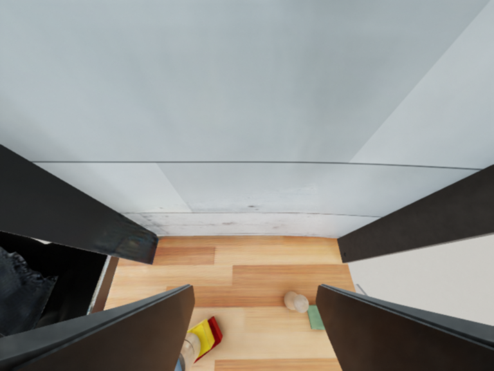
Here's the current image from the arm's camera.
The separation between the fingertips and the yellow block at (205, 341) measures 19 cm.
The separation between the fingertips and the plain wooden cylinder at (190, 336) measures 18 cm.
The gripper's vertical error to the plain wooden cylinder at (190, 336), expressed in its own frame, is 15 cm down.
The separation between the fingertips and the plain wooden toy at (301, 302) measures 19 cm.
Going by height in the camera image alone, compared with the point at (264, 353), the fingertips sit higher.
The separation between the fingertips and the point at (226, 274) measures 24 cm.
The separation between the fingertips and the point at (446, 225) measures 18 cm.
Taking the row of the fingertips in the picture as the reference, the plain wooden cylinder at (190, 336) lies below it.
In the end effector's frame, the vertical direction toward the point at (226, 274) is down.
